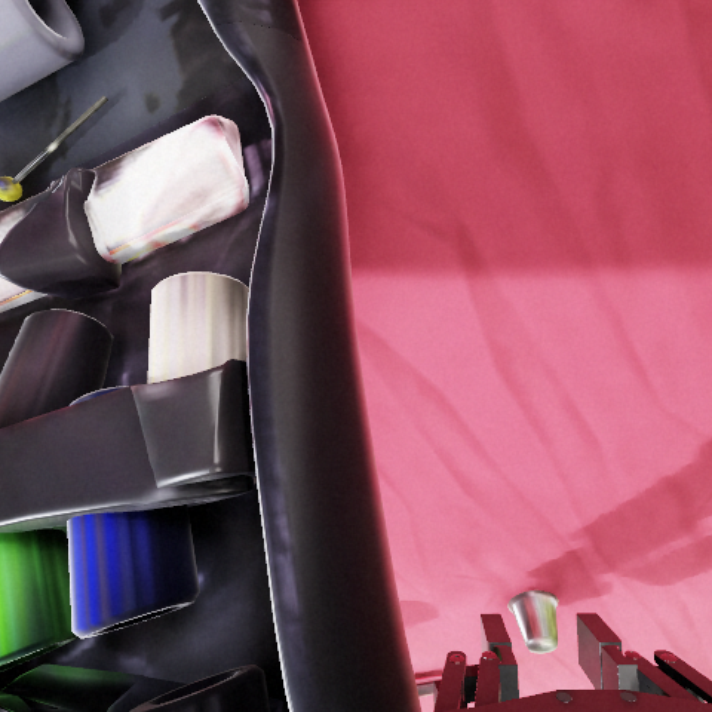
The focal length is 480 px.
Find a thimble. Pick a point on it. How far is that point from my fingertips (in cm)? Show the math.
Where the fingertips would meet: pixel (541, 642), depth ≈ 17.0 cm
Thimble: pixel (540, 629), depth ≈ 17.5 cm
Ahead = object depth − fingertip depth = 17.5 − 17.0 = 0.5 cm
Right of the fingertips ≈ 0.1 cm
Down from the fingertips ≈ -0.2 cm
Distance = √(ahead² + right² + down²) = √(0.5² + 0.1² + (-0.2)²) = 0.5 cm
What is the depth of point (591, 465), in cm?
14.5
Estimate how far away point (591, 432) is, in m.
0.137
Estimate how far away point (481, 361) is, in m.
0.123
